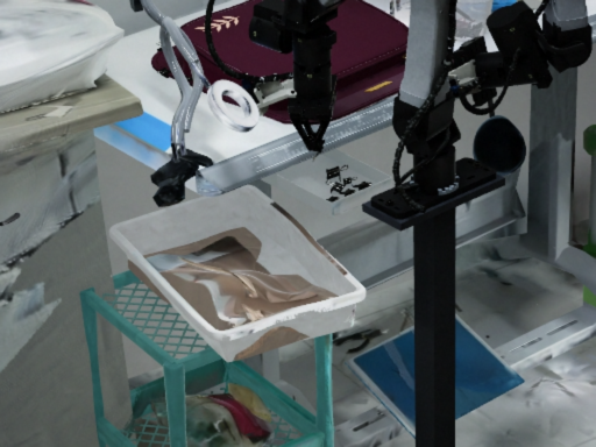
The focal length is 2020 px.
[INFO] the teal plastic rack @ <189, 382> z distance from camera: 3.41 m
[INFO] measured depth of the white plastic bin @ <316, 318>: 3.01 m
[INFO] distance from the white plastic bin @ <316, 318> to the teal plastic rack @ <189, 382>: 0.47 m
